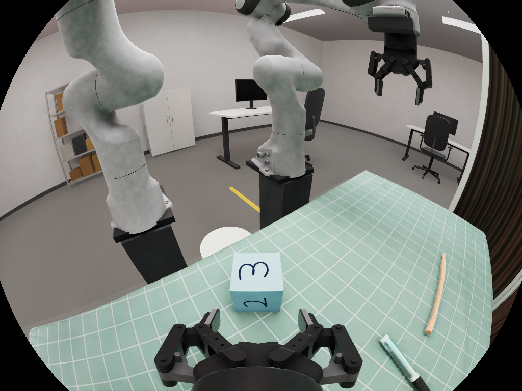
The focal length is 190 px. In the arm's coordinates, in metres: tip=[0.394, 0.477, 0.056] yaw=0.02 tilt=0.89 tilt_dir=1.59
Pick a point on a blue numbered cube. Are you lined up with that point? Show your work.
Blue numbered cube: pixel (263, 271)
Spot straight below the gripper: (259, 333)
Offset right in the image ≈ 0.004 m
Offset up in the image ≈ 0.069 m
Image right, in the arm's axes = (cos(yaw), sin(yaw)) = (cos(0.02), sin(0.02)) = (1.000, 0.020)
Image up, in the arm's axes = (-sin(yaw), cos(yaw)) = (-0.020, 1.000)
Move = offset right * image right + offset up * image up = 0.004 * (1.000, 0.020) + 0.069 * (-0.020, 1.000) = (0.003, 0.069) m
Goal = tip + move = (0.394, 0.477) + (0.003, 0.069) = (0.397, 0.546) m
Length of the move = sqrt(0.003^2 + 0.069^2) = 0.069 m
Lined up (within 0.02 m)? 0.069 >= 0.02, so no
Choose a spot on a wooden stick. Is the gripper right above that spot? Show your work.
Wooden stick: pixel (442, 276)
Spot straight below the gripper: (259, 333)
Offset right in the image ≈ 0.383 m
Offset up in the image ≈ 0.030 m
Image right, in the arm's axes = (cos(yaw), sin(yaw)) = (cos(0.02), sin(0.02)) = (1.000, 0.020)
Image up, in the arm's axes = (-sin(yaw), cos(yaw)) = (-0.020, 1.000)
Move = offset right * image right + offset up * image up = 0.383 * (1.000, 0.020) + 0.030 * (-0.020, 1.000) = (0.382, 0.038) m
Goal = tip + move = (0.394, 0.477) + (0.382, 0.038) = (0.776, 0.515) m
Length of the move = sqrt(0.382^2 + 0.038^2) = 0.384 m
Lined up (within 0.02 m)? 0.384 >= 0.02, so no
